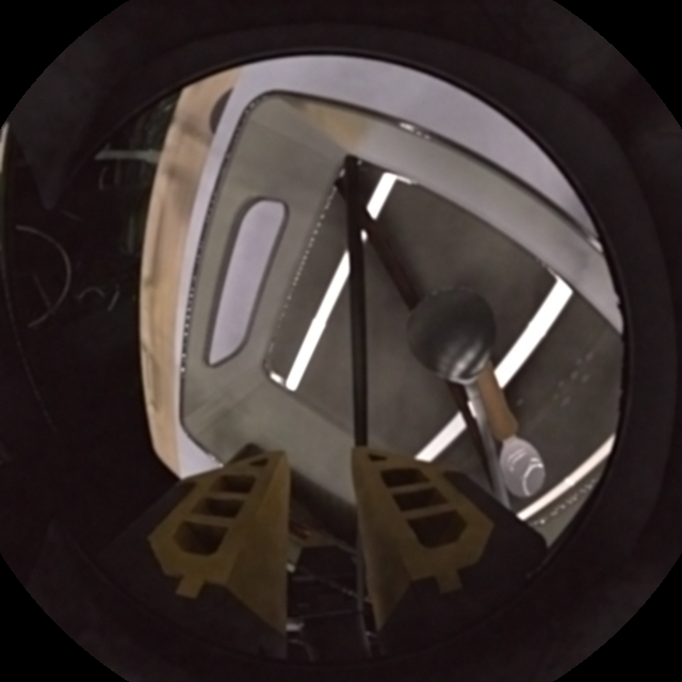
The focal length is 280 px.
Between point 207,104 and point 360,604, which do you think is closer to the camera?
point 360,604

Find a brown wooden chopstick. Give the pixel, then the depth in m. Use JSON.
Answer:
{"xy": [407, 295], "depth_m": 0.126}

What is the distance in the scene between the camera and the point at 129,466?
100.6cm

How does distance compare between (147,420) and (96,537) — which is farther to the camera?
(147,420)

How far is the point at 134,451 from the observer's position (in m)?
1.08

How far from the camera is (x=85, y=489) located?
2.523 feet

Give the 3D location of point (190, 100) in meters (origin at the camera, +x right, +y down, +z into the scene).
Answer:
(-0.135, -0.216, 0.155)

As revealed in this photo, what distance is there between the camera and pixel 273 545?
0.06 m

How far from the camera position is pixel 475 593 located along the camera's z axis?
0.081 ft

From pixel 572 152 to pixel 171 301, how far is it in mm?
296

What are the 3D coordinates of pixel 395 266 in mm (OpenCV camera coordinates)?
(25, -34, 123)

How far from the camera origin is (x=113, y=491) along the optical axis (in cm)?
85.6

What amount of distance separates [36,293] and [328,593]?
152.5 centimetres

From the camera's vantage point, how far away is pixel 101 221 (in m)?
0.94

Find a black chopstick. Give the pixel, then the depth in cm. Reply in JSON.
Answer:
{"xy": [360, 412], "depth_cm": 10.5}

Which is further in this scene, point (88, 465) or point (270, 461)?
point (88, 465)

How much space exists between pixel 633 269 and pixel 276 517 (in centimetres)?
8.4

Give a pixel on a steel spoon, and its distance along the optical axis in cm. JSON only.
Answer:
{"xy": [464, 337], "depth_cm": 10.9}

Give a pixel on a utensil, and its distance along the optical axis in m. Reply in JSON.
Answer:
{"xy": [519, 460], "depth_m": 0.134}

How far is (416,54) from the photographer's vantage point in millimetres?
9

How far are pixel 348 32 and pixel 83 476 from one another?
1.64m
